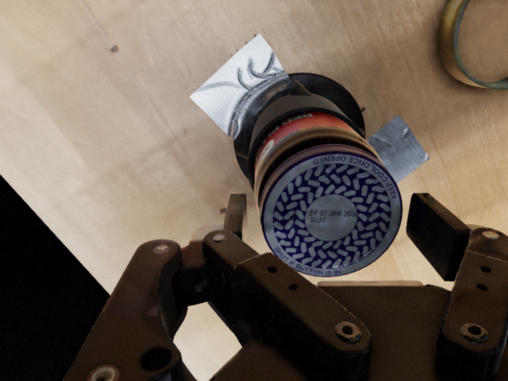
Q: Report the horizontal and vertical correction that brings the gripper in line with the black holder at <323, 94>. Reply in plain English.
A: Slide 1.6 cm right and 3.9 cm up.
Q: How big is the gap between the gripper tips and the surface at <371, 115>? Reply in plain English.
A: Close to 13.6 cm.
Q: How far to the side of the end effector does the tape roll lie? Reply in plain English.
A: My estimate is 10.2 cm right.
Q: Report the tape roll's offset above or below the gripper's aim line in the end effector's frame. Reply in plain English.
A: That's 6.5 cm up, gripper frame.
